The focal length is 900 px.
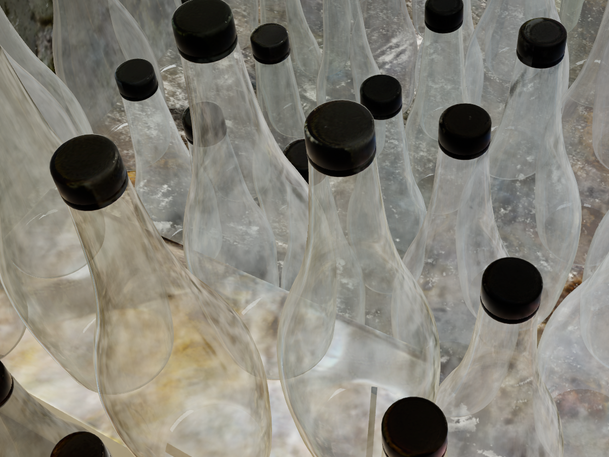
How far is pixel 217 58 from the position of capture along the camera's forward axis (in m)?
0.432

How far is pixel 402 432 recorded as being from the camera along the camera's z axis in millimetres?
400

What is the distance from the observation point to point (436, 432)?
0.398 m

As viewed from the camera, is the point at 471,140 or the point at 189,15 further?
the point at 471,140

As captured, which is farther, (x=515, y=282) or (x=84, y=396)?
(x=84, y=396)

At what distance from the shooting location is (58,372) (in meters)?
0.657

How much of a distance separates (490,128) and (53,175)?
0.251 m

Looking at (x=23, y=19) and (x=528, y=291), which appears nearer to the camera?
(x=528, y=291)

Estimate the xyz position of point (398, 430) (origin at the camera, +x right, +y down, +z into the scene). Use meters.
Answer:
(0.042, 0.090, 0.401)

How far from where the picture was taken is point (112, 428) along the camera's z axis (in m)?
0.625

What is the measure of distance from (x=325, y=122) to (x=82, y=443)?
0.225 meters

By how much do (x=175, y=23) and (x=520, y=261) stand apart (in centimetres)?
20.5

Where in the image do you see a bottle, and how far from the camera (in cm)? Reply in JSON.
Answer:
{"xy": [161, 390], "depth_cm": 46.3}

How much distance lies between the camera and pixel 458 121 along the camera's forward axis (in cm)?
51.1

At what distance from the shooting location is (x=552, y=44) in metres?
0.546

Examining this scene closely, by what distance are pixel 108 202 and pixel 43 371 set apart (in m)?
0.319

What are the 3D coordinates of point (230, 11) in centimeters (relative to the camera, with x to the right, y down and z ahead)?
(-3.5, -10.4, 42.9)

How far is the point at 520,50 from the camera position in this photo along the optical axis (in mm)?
559
